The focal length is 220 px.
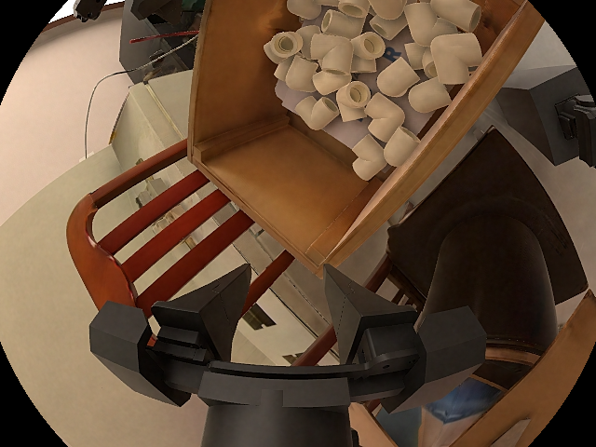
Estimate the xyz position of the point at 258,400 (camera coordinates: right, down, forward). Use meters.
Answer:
(-0.012, 0.054, 0.051)

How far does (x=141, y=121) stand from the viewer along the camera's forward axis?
0.478 metres

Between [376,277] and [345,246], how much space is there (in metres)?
0.350

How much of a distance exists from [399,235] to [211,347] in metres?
0.505

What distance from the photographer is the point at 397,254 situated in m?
0.534

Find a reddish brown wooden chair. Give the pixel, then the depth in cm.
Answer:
[87, 256], 22.3 cm

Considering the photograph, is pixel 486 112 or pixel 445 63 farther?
pixel 486 112

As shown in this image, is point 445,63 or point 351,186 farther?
point 351,186

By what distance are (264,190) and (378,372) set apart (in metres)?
0.303

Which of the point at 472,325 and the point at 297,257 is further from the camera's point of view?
the point at 297,257

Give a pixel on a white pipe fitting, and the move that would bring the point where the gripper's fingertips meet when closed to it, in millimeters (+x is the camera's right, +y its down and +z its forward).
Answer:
[335, 63], offset (49, -205, 38)

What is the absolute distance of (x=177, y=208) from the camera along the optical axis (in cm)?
50.1

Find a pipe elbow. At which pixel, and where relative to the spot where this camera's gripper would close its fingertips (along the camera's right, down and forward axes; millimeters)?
(366,51), offset (83, -220, 26)

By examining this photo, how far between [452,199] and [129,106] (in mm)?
890

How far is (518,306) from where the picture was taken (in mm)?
157

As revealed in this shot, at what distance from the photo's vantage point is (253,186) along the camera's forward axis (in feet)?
1.105

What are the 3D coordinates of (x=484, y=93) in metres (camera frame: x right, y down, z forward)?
(0.118, -0.082, 0.087)

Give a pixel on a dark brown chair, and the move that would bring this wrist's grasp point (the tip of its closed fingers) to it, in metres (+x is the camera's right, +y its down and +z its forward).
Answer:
(418,231), offset (0.285, -0.014, 0.300)

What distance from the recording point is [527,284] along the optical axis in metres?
0.170

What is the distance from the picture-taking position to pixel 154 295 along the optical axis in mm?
259

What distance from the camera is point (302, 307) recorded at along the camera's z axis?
559 mm
